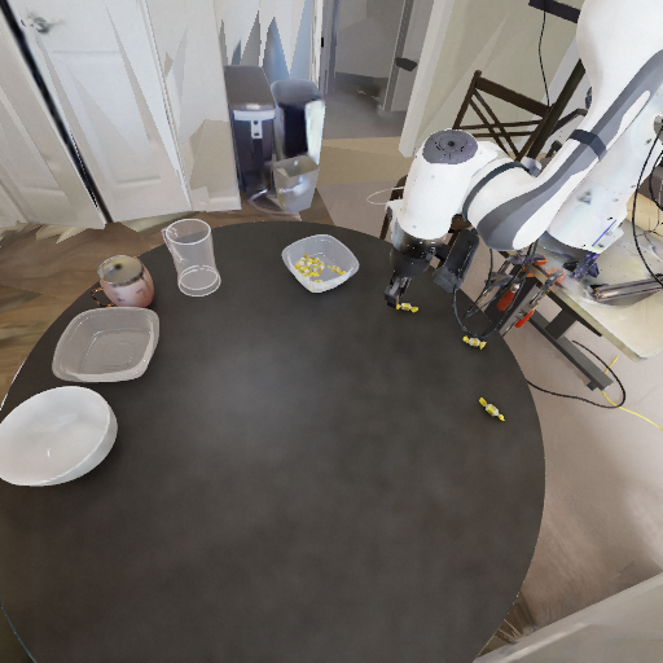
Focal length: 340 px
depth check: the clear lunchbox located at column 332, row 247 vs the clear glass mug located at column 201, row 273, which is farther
The clear lunchbox.

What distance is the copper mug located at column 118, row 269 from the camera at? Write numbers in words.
Seven hundred seventy-three millimetres.

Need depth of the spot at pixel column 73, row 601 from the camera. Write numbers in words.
Four hundred eighty millimetres.

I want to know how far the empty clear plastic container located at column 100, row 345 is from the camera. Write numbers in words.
Seven hundred twenty-three millimetres.

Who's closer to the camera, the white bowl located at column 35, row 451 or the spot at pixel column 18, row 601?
The spot at pixel column 18, row 601.

